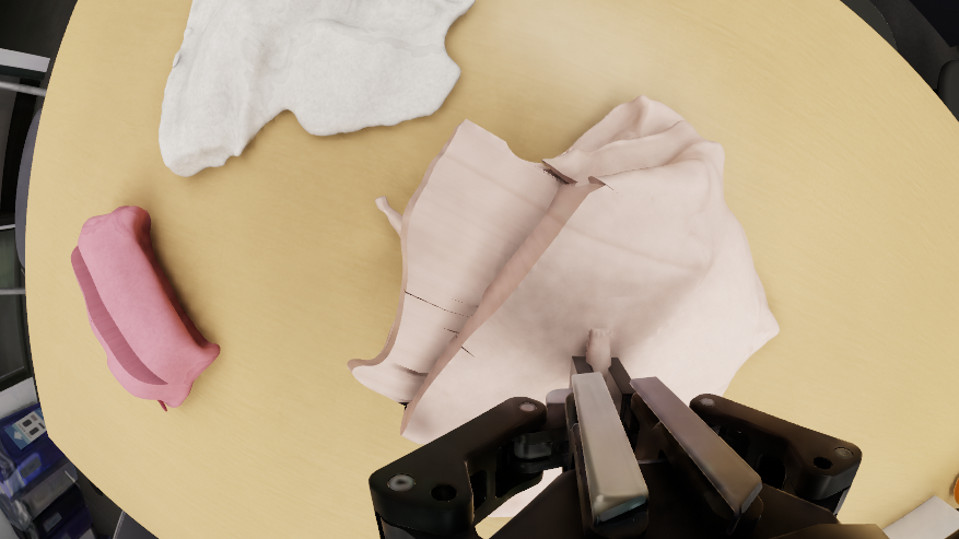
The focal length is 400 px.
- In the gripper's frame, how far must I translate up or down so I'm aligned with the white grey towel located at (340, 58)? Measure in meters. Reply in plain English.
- Move the gripper 0.180 metres up.
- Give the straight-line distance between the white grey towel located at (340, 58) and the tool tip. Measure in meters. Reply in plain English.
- 0.258 metres away.
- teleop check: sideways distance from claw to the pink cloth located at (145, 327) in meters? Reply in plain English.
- 0.319 metres left, roughly.
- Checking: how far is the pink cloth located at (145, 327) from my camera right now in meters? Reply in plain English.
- I'd say 0.219 metres.
